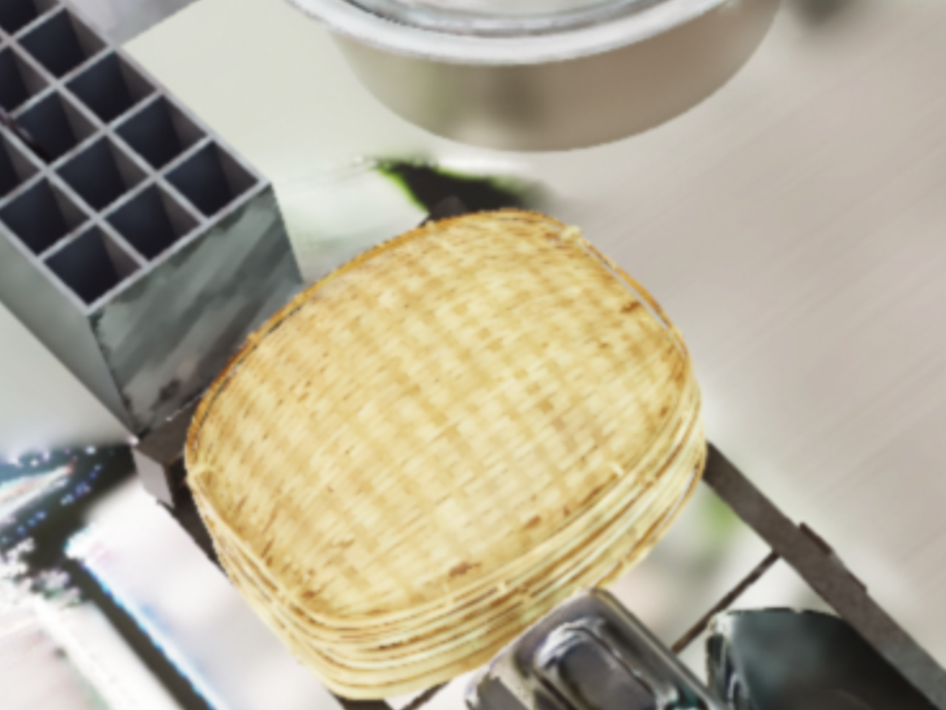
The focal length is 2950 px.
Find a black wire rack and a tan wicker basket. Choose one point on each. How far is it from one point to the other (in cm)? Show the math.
Black wire rack: at (872, 619), depth ≈ 113.5 cm
Tan wicker basket: at (475, 557), depth ≈ 107.9 cm
Difference in the image plane ≈ 14.8 cm
Depth difference = 113.5 - 107.9 = 5.6 cm
Total distance = √(difference in the image plane² + depth difference²) = √(14.8² + 5.6²) = 15.8 cm
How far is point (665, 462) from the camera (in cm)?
112.9
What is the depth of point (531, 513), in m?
1.087
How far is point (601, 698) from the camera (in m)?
1.057
